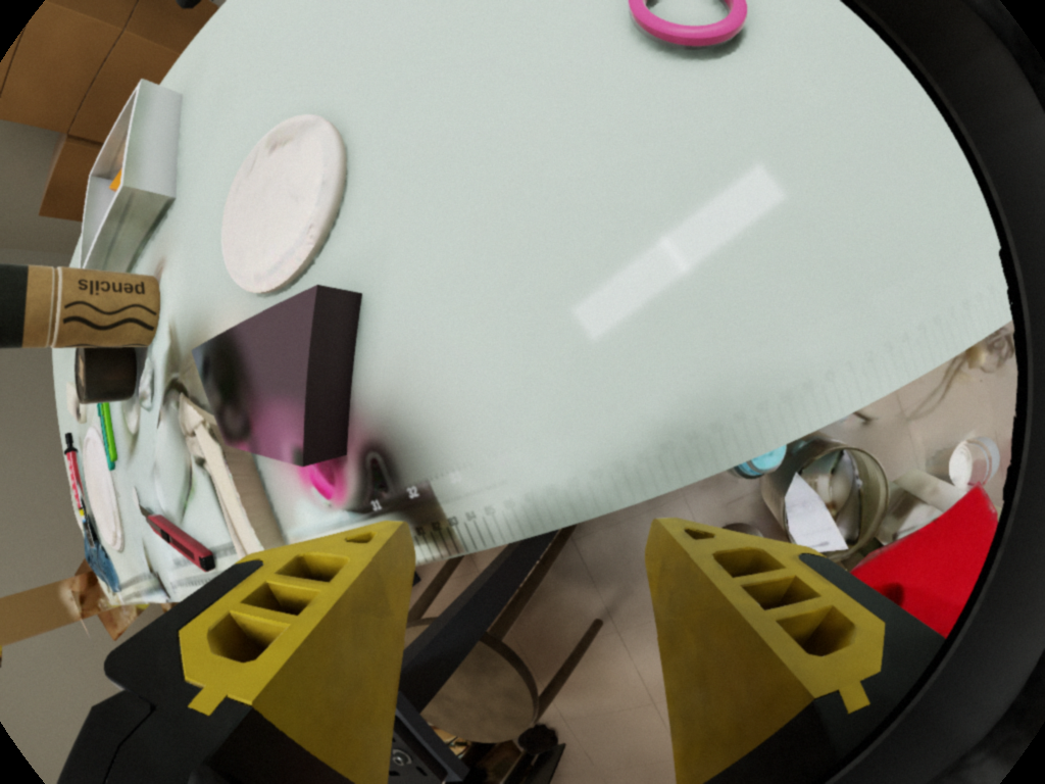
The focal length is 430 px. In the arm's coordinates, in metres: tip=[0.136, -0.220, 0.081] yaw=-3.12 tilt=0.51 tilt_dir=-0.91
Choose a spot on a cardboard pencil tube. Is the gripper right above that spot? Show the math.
Cardboard pencil tube: at (61, 323)
Where the gripper would land: (589, 467)
Offset right in the picture ~ -0.371 m
Offset up in the picture ~ 0.086 m
Picture right, in the arm's axes = (cos(yaw), sin(yaw)) = (cos(-3.12), sin(-3.12)) = (-1.000, -0.022)
Picture up, in the arm's axes = (-sin(yaw), cos(yaw)) = (0.022, -1.000)
Move = offset right * picture right + offset up * picture up = -0.371 * (-1.000, -0.022) + 0.086 * (0.022, -1.000) = (0.373, -0.078) m
Target = tip + move = (0.136, -0.220) + (0.373, -0.078) = (0.509, -0.298) m
Distance to move = sqrt(0.373**2 + (-0.078)**2) = 0.381 m
Lined up (within 0.02 m)? 0.381 >= 0.02, so no
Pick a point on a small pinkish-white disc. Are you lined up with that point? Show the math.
Small pinkish-white disc: at (267, 193)
Where the gripper would land: (589, 467)
Offset right in the picture ~ -0.178 m
Offset up in the picture ~ 0.145 m
Picture right, in the arm's axes = (cos(yaw), sin(yaw)) = (cos(-3.12), sin(-3.12)) = (-1.000, -0.022)
Picture up, in the arm's axes = (-sin(yaw), cos(yaw)) = (0.022, -1.000)
Move = offset right * picture right + offset up * picture up = -0.178 * (-1.000, -0.022) + 0.145 * (0.022, -1.000) = (0.181, -0.141) m
Target = tip + move = (0.136, -0.220) + (0.181, -0.141) = (0.317, -0.361) m
Distance to move = sqrt(0.181**2 + (-0.141)**2) = 0.229 m
Lined up (within 0.02 m)? 0.229 >= 0.02, so no
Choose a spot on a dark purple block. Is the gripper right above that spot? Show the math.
Dark purple block: at (264, 383)
Where the gripper would land: (589, 467)
Offset right in the picture ~ -0.148 m
Offset up in the picture ~ 0.034 m
Picture right, in the arm's axes = (cos(yaw), sin(yaw)) = (cos(-3.12), sin(-3.12)) = (-1.000, -0.022)
Picture up, in the arm's axes = (-sin(yaw), cos(yaw)) = (0.022, -1.000)
Move = offset right * picture right + offset up * picture up = -0.148 * (-1.000, -0.022) + 0.034 * (0.022, -1.000) = (0.149, -0.031) m
Target = tip + move = (0.136, -0.220) + (0.149, -0.031) = (0.285, -0.251) m
Distance to move = sqrt(0.149**2 + (-0.031)**2) = 0.152 m
Lined up (within 0.02 m)? 0.152 >= 0.02, so no
